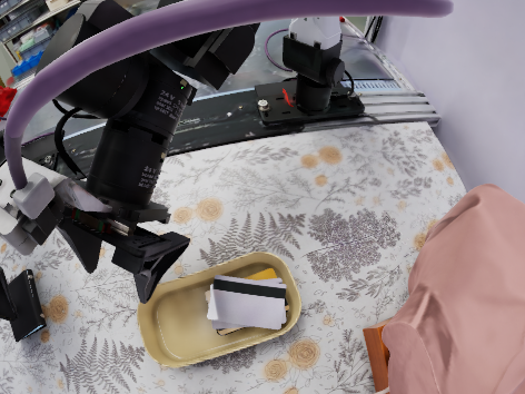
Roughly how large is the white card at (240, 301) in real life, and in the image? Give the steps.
Physical size: about 8.4 cm
Endpoints: (211, 297), (283, 307)
Size in pixels = sqrt((283 - 211)^2 + (307 - 297)^2) = 73 px
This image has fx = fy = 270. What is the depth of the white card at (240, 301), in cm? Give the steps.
Distance from the camera = focal length * physical size / size in pixels = 270 * 8.4 / 73 = 31.1 cm
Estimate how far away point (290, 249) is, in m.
0.350
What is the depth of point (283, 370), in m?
0.285
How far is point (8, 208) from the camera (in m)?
0.107
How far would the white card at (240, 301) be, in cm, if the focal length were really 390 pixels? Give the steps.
Distance from the camera = focal length * physical size / size in pixels = 390 * 8.4 / 73 = 44.9 cm
